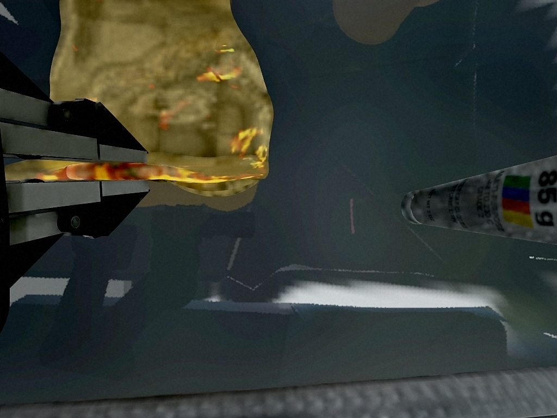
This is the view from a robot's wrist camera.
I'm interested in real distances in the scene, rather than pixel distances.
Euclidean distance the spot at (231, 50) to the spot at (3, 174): 200 mm.
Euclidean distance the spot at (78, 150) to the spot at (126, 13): 212 mm.
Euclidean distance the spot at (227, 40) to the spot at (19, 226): 209 mm.
